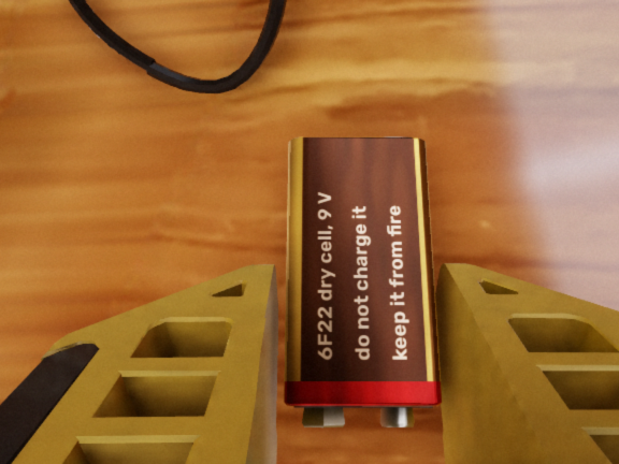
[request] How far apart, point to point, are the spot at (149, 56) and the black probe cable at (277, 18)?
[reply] Approx. 1.4 in
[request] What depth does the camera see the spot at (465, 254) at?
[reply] Approx. 4.8 in
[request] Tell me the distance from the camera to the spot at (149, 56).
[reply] Approx. 5.3 in
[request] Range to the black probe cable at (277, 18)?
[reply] Approx. 4.7 in
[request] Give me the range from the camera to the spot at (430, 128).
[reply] Approx. 4.9 in
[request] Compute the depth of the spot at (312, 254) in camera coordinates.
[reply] Approx. 3.5 in
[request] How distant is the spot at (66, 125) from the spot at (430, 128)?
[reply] Approx. 3.5 in
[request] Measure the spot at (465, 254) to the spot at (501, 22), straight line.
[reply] Approx. 2.1 in
